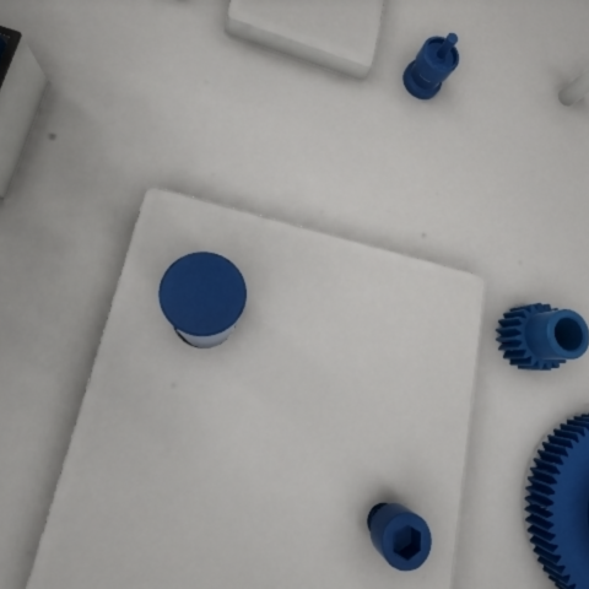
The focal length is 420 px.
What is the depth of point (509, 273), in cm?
15.3
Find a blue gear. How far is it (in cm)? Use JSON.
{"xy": [539, 325], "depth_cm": 13.2}
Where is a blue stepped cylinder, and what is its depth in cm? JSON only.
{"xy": [444, 50], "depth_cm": 14.0}
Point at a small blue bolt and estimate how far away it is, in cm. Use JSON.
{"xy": [400, 530], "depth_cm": 10.5}
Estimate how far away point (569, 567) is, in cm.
12.8
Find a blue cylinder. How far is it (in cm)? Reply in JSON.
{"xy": [211, 309], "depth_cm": 7.9}
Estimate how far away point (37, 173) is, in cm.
12.3
